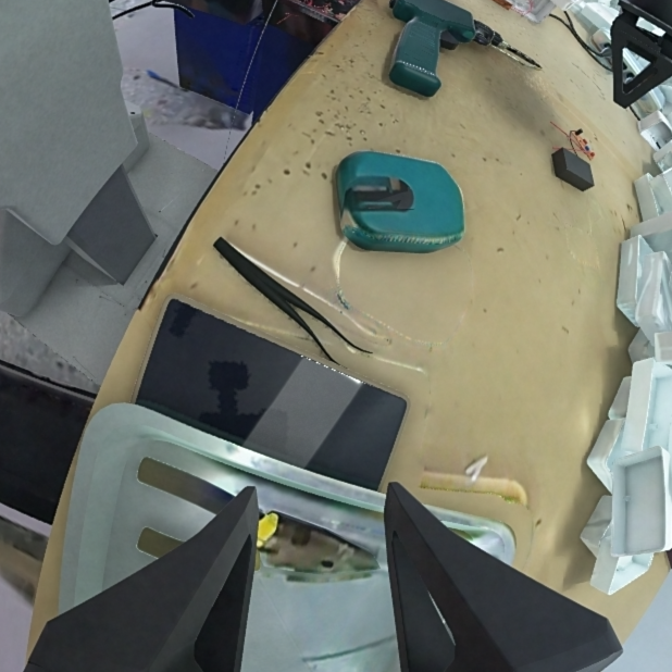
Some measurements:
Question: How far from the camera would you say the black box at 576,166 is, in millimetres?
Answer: 296 millimetres

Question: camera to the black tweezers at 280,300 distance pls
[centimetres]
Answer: 21.7 centimetres

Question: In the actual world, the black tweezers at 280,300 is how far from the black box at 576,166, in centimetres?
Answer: 32.4 centimetres

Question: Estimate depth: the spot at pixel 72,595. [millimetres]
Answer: 142 millimetres

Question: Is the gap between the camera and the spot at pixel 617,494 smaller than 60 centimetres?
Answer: yes

